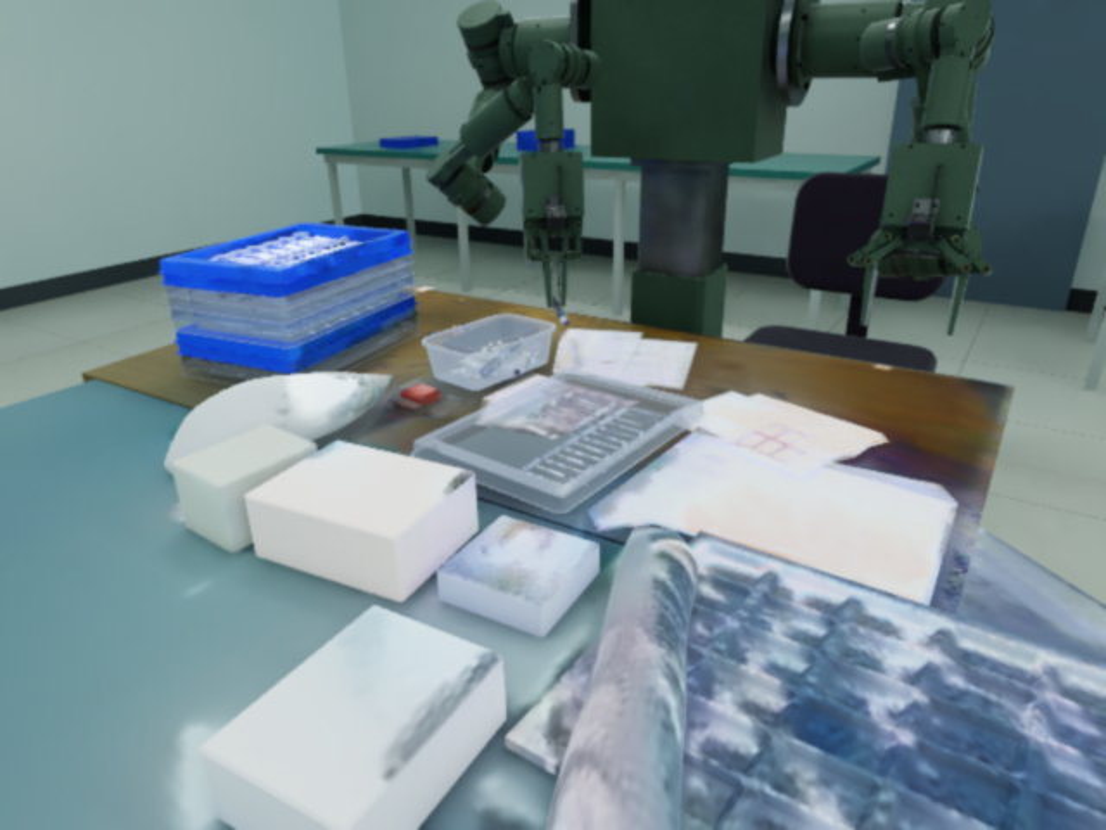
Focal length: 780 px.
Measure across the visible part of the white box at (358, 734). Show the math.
Physical size ≈ 12.7 cm
Edges: (301, 664), (426, 817)
Size in pixels = sqrt((426 - 301)^2 + (817 - 664)^2) = 198 px
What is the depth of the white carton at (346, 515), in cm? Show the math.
Physical size ≈ 20.3 cm
Edges: (247, 493), (464, 542)
Size in pixels = sqrt((464 - 247)^2 + (542 - 493)^2) = 222 px
Depth = focal length * physical size / size in pixels = 780 * 20.3 / 222 = 71.3 cm
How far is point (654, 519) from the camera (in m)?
0.774
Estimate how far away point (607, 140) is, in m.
1.364
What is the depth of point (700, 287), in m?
1.391
